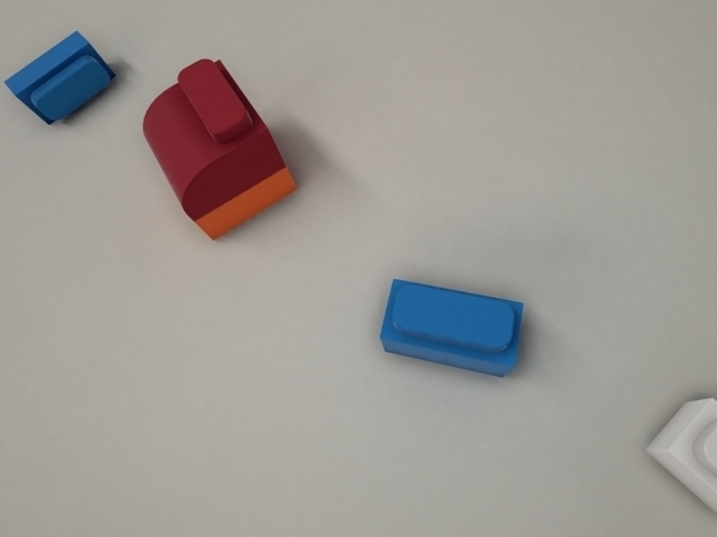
Query: depth check: the small blue block seen at column 76, row 65 vs the red block seen at column 207, row 162, which is farther
Result: The small blue block is further.
Query: From the camera, how far is the point at column 454, row 410? In cm, please.
Result: 11.1 centimetres, roughly.
Query: What is the Euclidean distance between the point at column 585, row 31 and the small blue block seen at column 76, row 65? In cm, please.
Result: About 17.6 centimetres, straight-line.
Query: The point at column 460, row 330: more than 5 centimetres from the lens or not? Answer yes or no.
Result: Yes.
Query: i need the depth for the point at column 182, row 137
In cm, please.
Result: 11.7 centimetres or so.
